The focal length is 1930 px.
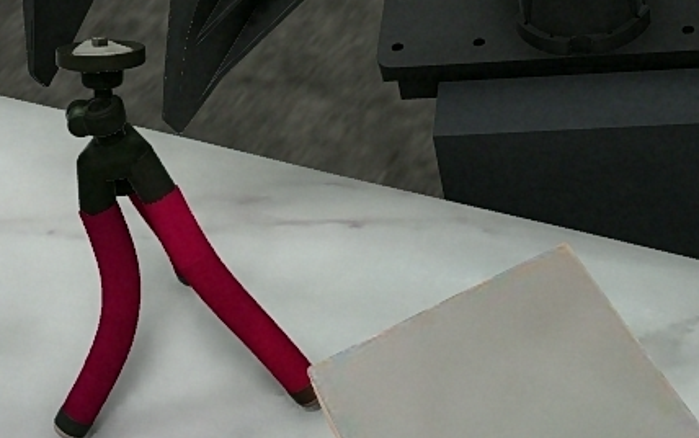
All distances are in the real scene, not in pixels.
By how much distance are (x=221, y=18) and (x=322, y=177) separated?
0.203 meters

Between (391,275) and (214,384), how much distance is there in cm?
9.2

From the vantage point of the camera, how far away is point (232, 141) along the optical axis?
79.91 inches

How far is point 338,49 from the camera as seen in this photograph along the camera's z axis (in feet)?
6.911

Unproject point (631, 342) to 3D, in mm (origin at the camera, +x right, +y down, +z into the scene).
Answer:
(85, 37, 578)

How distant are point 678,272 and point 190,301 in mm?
215

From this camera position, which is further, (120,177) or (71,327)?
(71,327)

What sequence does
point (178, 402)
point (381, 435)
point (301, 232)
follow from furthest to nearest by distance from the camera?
point (301, 232), point (178, 402), point (381, 435)

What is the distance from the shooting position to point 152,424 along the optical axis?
2.664 feet

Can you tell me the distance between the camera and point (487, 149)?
91.3 centimetres

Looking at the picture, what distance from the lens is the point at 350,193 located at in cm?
90.4

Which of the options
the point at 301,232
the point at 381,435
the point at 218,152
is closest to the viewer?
the point at 381,435

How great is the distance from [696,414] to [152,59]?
4.757ft

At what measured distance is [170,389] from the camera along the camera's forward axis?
824 mm

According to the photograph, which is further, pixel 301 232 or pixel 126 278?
pixel 301 232

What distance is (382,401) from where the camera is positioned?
57.8cm

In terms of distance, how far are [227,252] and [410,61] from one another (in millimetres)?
135

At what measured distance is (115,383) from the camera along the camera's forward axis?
31.63 inches

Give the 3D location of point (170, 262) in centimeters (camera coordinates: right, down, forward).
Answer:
(-8.1, 2.0, 87.9)

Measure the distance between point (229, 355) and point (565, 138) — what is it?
194 millimetres

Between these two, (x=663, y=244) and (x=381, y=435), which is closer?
(x=381, y=435)

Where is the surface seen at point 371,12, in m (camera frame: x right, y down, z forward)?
(0.024, -0.229, 2.143)

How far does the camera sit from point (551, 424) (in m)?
0.561
